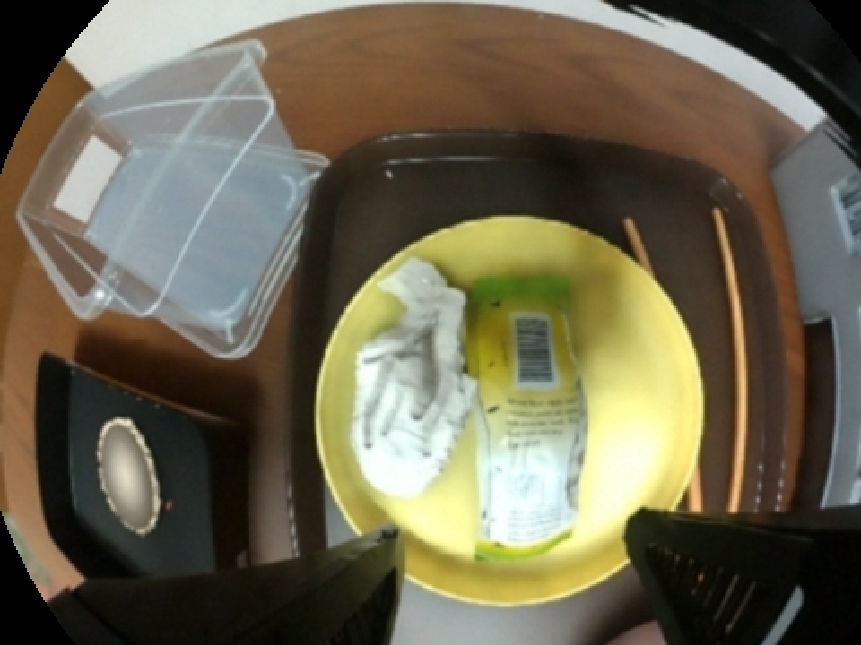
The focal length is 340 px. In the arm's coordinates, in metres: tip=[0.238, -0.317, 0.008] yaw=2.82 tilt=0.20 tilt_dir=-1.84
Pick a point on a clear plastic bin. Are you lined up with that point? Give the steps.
Clear plastic bin: at (198, 154)
Spot straight below the gripper: (503, 488)
Offset right in the image ≈ -0.119 m
Offset up in the image ≈ 0.125 m
Image right, in the arm's axes = (cos(yaw), sin(yaw)) = (cos(2.82), sin(2.82)) = (-0.949, 0.316)
Image up, in the arm's axes = (-sin(yaw), cos(yaw)) = (-0.316, -0.949)
Move = offset right × image right + offset up × image up = -0.119 × (-0.949, 0.316) + 0.125 × (-0.316, -0.949) = (0.073, -0.156) m
Target = tip + move = (0.238, -0.317) + (0.073, -0.156) = (0.311, -0.473) m
Length of the move = √(0.073² + (-0.156)²) = 0.172 m
Lined up (within 0.02 m)? 0.172 ≥ 0.02, so no
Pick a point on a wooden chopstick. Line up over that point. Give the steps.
Wooden chopstick: at (720, 230)
Spot straight below the gripper: (503, 488)
Offset right in the image ≈ 0.155 m
Offset up in the image ≈ 0.141 m
Image right, in the arm's axes = (cos(yaw), sin(yaw)) = (cos(2.82), sin(2.82)) = (-0.949, 0.316)
Image up, in the arm's axes = (-sin(yaw), cos(yaw)) = (-0.316, -0.949)
Move = offset right × image right + offset up × image up = 0.155 × (-0.949, 0.316) + 0.141 × (-0.316, -0.949) = (-0.192, -0.085) m
Target = tip + move = (0.238, -0.317) + (-0.192, -0.085) = (0.046, -0.402) m
Length of the move = √((-0.192)² + (-0.085)²) = 0.210 m
Already lined up (within 0.02 m)? 0.210 ≥ 0.02, so no
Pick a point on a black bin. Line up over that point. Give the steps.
Black bin: at (203, 506)
Spot straight below the gripper: (503, 488)
Offset right in the image ≈ -0.181 m
Offset up in the image ≈ -0.038 m
Image right, in the arm's axes = (cos(yaw), sin(yaw)) = (cos(2.82), sin(2.82)) = (-0.949, 0.316)
Image up, in the arm's axes = (-sin(yaw), cos(yaw)) = (-0.316, -0.949)
Move = offset right × image right + offset up × image up = -0.181 × (-0.949, 0.316) + (-0.038) × (-0.316, -0.949) = (0.184, -0.021) m
Target = tip + move = (0.238, -0.317) + (0.184, -0.021) = (0.422, -0.338) m
Length of the move = √(0.184² + (-0.021)²) = 0.185 m
Already lined up (within 0.02 m)? 0.185 ≥ 0.02, so no
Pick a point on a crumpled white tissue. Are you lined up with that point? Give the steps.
Crumpled white tissue: at (395, 378)
Spot straight below the gripper: (503, 488)
Offset right in the image ≈ -0.046 m
Offset up in the image ≈ 0.047 m
Image right, in the arm's axes = (cos(yaw), sin(yaw)) = (cos(2.82), sin(2.82)) = (-0.949, 0.316)
Image up, in the arm's axes = (-sin(yaw), cos(yaw)) = (-0.316, -0.949)
Move = offset right × image right + offset up × image up = -0.046 × (-0.949, 0.316) + 0.047 × (-0.316, -0.949) = (0.029, -0.059) m
Target = tip + move = (0.238, -0.317) + (0.029, -0.059) = (0.267, -0.376) m
Length of the move = √(0.029² + (-0.059)²) = 0.066 m
Lined up (within 0.02 m)? 0.066 ≥ 0.02, so no
